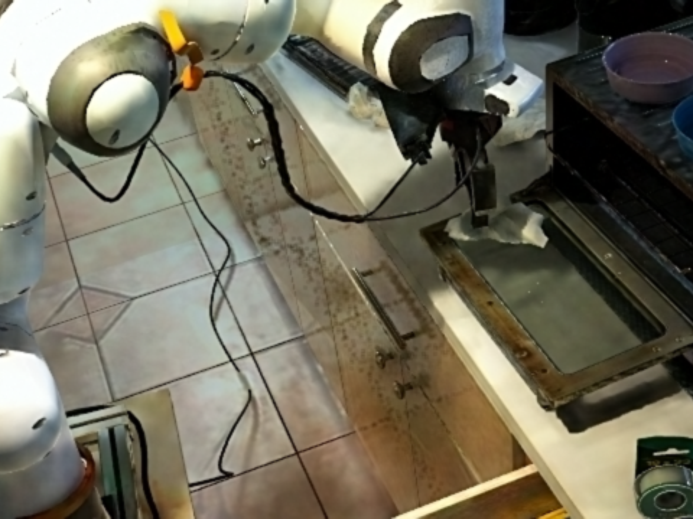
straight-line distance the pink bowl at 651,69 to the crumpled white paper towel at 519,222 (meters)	0.24
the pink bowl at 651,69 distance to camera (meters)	1.34
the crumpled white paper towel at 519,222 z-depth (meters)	1.40
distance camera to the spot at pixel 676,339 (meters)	1.25
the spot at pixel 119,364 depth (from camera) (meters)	2.80
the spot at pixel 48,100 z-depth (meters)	0.92
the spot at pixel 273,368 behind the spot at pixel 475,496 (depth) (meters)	1.43
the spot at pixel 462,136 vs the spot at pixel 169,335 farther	spot at pixel 169,335
